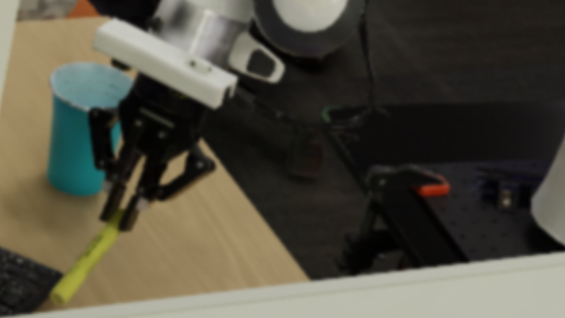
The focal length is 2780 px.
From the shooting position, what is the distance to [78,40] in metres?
3.190

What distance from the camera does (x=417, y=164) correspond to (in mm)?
3083

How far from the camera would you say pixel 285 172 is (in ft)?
14.813

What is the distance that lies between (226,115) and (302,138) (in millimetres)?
202

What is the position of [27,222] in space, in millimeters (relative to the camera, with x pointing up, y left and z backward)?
(-66, 262, -2854)

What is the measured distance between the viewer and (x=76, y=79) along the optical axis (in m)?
2.918

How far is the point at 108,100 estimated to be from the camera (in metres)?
2.929

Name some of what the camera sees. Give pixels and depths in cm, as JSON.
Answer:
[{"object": "yellow highlighter", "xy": [70, 277], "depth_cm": 258.7}]

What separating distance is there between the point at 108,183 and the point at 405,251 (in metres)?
0.461

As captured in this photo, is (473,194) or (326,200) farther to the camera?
(326,200)

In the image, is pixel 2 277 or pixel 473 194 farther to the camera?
pixel 473 194

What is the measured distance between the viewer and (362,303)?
1918mm

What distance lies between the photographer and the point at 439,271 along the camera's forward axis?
1.944 metres

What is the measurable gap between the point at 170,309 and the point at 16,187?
108.8 cm

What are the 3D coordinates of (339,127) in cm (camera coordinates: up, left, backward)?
(3.0, -5.3, -256.6)

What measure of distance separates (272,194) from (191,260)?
1.593 metres

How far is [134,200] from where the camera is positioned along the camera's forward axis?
2.617m
